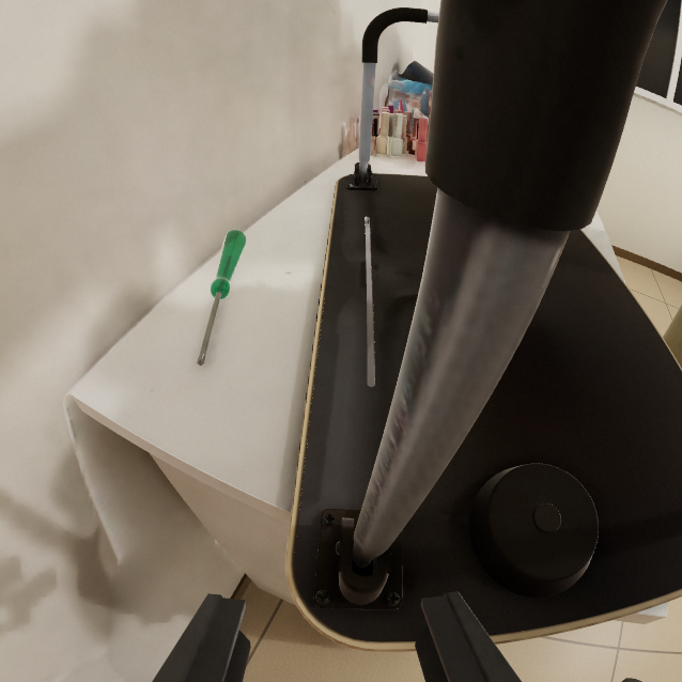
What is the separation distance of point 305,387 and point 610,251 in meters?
0.456

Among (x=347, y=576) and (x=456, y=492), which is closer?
(x=347, y=576)

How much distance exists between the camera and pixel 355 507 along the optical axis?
200 millimetres

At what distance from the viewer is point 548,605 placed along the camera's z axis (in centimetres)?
15.2

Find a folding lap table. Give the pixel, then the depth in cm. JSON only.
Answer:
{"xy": [484, 335], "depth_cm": 4.6}

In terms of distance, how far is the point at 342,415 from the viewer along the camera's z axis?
24.5 cm

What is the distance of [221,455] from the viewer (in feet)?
0.758

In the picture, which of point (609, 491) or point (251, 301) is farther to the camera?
point (251, 301)

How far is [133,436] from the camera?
0.245 meters

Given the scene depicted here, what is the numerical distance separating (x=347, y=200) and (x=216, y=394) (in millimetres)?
325

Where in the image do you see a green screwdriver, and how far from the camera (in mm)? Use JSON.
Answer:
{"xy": [231, 247], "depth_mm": 377}

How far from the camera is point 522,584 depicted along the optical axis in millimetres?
156

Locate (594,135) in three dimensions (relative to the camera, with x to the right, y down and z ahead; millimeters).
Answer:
(21, -17, 25)

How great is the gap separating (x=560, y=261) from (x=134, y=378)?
442 millimetres

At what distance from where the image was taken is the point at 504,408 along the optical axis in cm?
24.7

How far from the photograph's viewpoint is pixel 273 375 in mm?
281

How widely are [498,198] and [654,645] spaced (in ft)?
4.313

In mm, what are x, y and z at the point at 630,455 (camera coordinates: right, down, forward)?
(202, 77, 214)

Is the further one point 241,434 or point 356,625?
point 241,434
